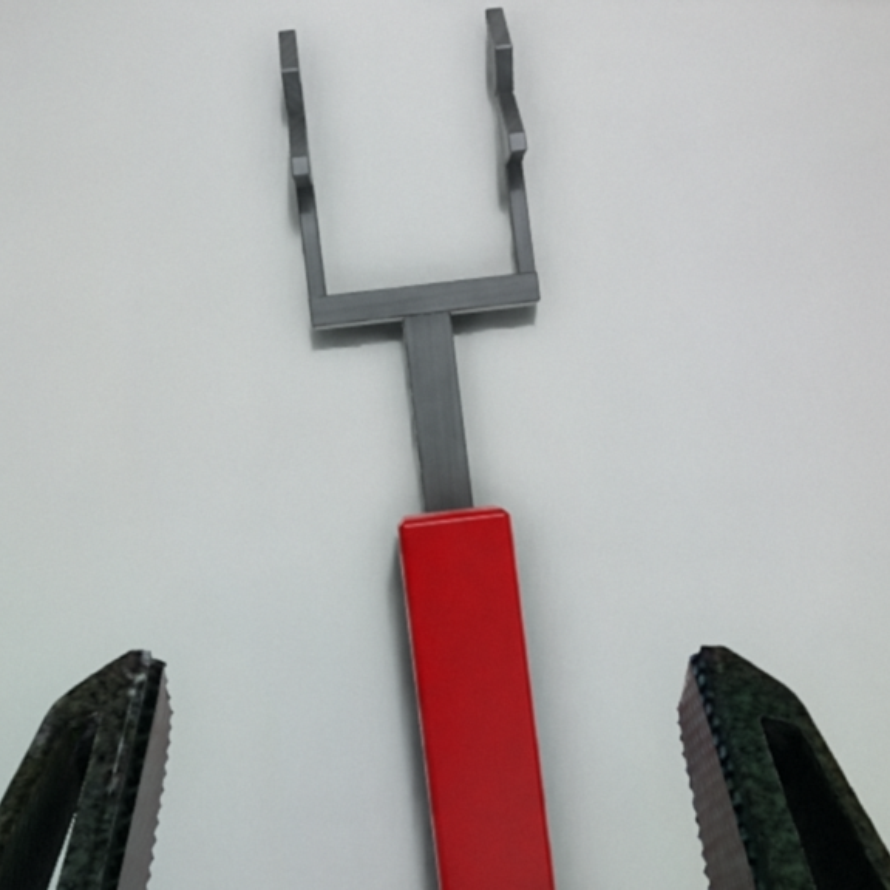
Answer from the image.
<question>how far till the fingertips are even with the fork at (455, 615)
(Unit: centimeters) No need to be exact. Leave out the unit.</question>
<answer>5</answer>
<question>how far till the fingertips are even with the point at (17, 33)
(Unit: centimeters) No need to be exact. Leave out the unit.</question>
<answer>12</answer>
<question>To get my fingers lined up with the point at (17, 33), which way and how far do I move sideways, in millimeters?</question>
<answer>left 69</answer>
